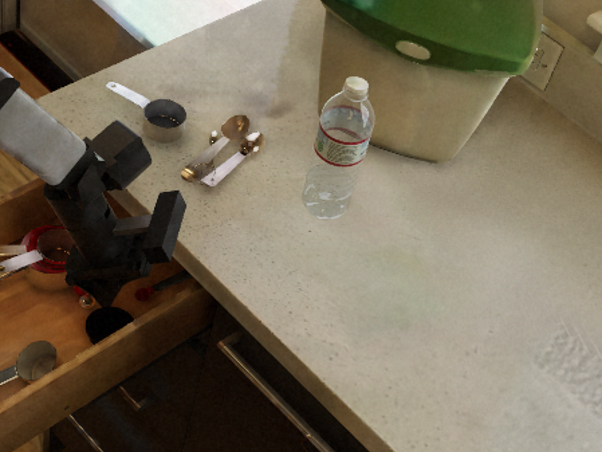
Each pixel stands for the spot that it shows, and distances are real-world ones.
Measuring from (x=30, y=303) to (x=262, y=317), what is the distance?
33.2 cm

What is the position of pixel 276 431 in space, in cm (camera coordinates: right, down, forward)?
(-3.1, 26.1, 135.8)

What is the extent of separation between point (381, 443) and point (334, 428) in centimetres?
9.6

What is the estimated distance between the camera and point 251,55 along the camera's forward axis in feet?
5.10

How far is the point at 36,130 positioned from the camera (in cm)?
102.0

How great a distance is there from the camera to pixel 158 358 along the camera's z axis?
1.39m

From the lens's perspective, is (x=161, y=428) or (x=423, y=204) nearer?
(x=423, y=204)

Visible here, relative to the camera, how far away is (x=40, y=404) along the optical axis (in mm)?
1226

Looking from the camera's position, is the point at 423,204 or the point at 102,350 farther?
the point at 423,204

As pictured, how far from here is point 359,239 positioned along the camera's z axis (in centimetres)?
135.9

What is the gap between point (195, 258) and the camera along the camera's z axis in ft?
4.22

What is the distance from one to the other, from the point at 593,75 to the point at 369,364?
0.58 metres

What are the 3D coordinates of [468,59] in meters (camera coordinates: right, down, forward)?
(0.199, -0.198, 1.306)

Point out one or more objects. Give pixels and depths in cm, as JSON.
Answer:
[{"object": "measuring spoons", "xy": [231, 132], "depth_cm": 143.8}, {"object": "metal measuring cup", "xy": [165, 125], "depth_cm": 142.3}, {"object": "clear water bottle", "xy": [345, 156], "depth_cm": 128.2}]

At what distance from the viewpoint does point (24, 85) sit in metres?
2.74

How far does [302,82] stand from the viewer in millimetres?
1538

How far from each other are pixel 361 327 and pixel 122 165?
0.34 m

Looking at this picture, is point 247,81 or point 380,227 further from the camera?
point 247,81
